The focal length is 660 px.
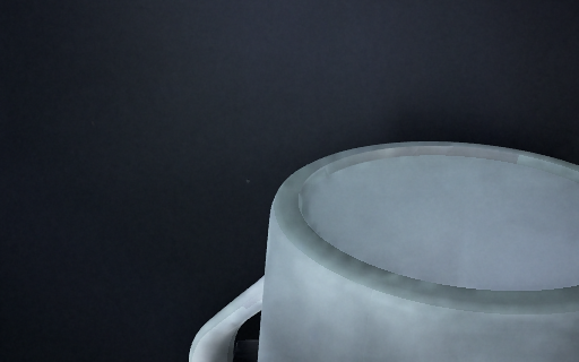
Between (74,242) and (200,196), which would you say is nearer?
(200,196)

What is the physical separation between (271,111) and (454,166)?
5.5 centimetres

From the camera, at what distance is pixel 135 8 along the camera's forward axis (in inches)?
6.88

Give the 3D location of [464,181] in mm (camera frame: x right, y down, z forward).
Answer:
(36, 0, 134)

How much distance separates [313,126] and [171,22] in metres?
0.05

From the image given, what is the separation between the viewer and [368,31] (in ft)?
0.52

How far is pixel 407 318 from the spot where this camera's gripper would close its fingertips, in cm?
8.0

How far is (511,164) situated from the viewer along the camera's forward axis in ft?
0.47

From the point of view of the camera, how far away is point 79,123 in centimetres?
19.6

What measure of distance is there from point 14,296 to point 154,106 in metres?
0.10

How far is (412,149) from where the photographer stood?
148mm

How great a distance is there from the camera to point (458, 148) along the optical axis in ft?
0.48

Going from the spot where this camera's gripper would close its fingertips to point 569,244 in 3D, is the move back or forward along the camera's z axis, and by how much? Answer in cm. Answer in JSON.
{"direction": "back", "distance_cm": 5.5}

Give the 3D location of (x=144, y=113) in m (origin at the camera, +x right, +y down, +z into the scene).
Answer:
(-0.042, -0.019, 0.188)

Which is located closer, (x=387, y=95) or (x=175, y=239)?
(x=387, y=95)

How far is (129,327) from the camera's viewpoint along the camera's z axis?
226 millimetres

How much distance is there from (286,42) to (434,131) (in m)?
0.04

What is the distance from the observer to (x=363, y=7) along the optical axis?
15.7 centimetres

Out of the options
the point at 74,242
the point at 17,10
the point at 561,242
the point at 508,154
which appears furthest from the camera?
the point at 74,242

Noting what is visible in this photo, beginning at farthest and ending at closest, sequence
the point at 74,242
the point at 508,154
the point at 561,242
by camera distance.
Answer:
1. the point at 74,242
2. the point at 508,154
3. the point at 561,242

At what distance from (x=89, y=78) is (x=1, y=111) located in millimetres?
36

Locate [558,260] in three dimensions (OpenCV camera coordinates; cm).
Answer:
(4.3, 1.3, 10.4)

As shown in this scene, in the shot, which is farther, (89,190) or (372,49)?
(89,190)

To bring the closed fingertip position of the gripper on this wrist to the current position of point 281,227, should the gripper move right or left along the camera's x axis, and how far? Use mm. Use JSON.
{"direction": "left", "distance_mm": 35}

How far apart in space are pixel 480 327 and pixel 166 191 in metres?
0.13

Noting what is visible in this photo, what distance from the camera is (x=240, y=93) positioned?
176 millimetres

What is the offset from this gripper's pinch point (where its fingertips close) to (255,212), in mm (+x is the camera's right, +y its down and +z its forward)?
(-44, -37, 26)
